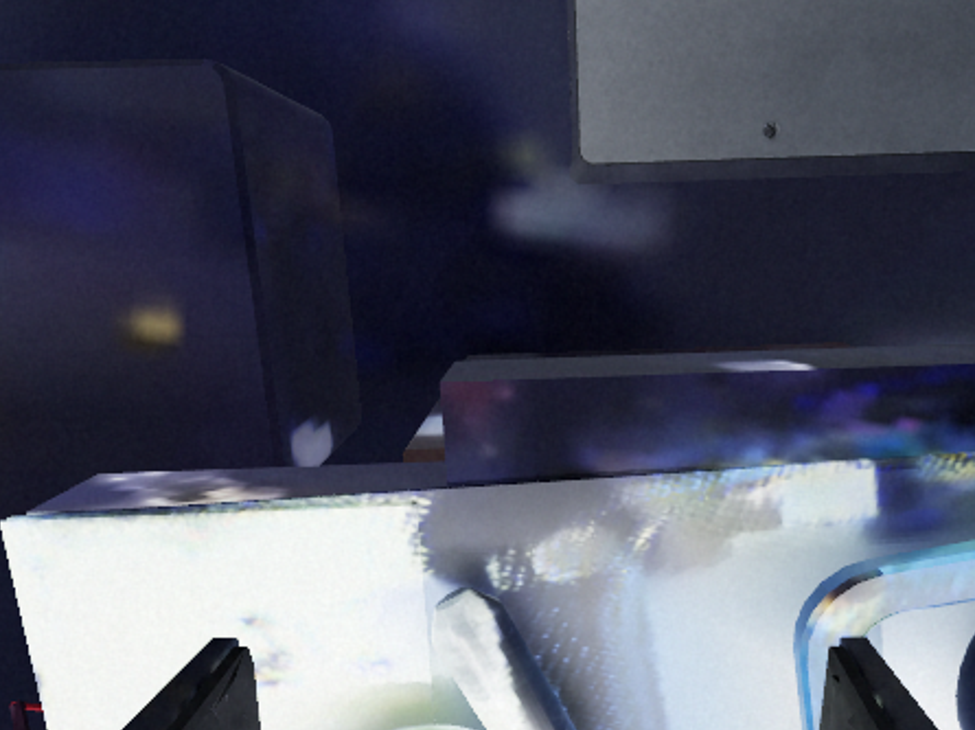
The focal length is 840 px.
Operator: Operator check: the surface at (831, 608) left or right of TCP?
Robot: right
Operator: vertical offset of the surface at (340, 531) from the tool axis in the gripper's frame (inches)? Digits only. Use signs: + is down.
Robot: 0.7
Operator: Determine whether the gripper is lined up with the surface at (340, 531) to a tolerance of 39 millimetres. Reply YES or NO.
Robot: NO.
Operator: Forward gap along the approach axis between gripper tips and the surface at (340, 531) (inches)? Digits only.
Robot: 4.7
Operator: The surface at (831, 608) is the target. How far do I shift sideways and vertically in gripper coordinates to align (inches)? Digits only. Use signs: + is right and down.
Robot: (2.7, 0.8)
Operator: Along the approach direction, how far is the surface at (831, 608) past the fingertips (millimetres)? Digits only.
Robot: 77
